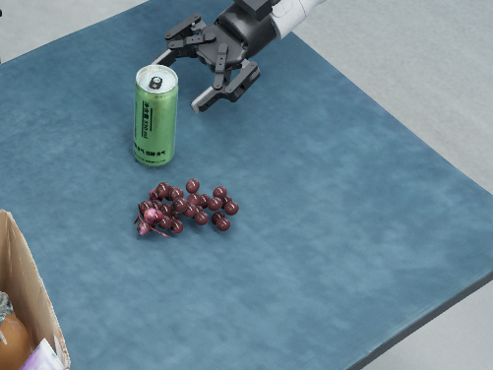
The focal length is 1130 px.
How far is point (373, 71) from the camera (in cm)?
290.9
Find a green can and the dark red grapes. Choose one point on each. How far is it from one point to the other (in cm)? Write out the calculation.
Green can: at (154, 123), depth ~ 151.7 cm
Dark red grapes: at (151, 218), depth ~ 147.4 cm
Offset in the image plane ~ 12.9 cm
Depth offset = 151.7 - 147.4 = 4.3 cm
Distance = sqrt(offset in the image plane**2 + depth offset**2) = sqrt(12.9**2 + 4.3**2) = 13.6 cm
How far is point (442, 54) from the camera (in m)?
2.983
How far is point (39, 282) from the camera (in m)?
1.246
